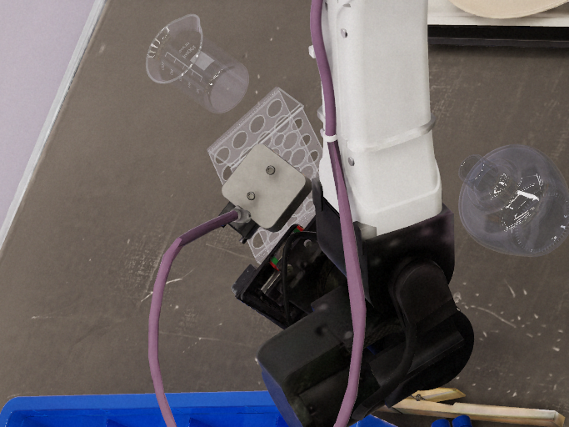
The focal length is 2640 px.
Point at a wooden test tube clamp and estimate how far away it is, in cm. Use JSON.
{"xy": [427, 402], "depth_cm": 181.9}
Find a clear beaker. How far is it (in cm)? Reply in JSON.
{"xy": [222, 84], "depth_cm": 206.5}
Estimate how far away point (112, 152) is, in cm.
216.5
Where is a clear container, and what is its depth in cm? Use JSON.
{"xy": [512, 188], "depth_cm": 177.4}
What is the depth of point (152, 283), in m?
2.070
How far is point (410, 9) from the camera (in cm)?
145.0
